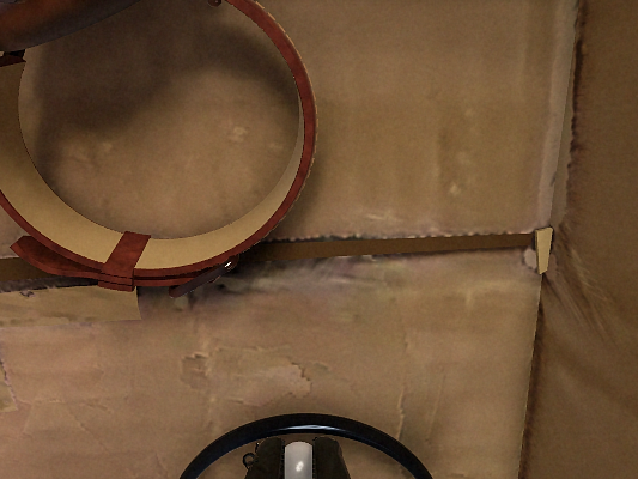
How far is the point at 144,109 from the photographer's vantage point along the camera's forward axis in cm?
8.3

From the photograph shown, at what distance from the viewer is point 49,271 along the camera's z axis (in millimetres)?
77

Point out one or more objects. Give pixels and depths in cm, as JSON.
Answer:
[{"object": "dark bangle", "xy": [201, 459], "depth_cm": 10.0}]

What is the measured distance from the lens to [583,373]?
3.38 inches

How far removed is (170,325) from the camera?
0.315 ft

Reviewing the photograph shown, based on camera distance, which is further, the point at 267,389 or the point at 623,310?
the point at 267,389

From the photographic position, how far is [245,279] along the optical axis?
93mm

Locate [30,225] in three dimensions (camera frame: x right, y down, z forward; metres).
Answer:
(-0.048, -0.002, 0.072)

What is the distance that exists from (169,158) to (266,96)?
0.074 ft

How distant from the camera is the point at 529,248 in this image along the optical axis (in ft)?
0.305

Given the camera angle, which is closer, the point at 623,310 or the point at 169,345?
the point at 623,310

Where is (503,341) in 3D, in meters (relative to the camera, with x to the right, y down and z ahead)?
(0.041, 0.023, 0.099)

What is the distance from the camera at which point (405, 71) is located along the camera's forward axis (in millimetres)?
83

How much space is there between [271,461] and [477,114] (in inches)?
3.00

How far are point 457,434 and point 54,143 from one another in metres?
0.109

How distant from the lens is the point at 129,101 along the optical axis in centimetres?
8.3

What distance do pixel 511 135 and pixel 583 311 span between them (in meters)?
0.036
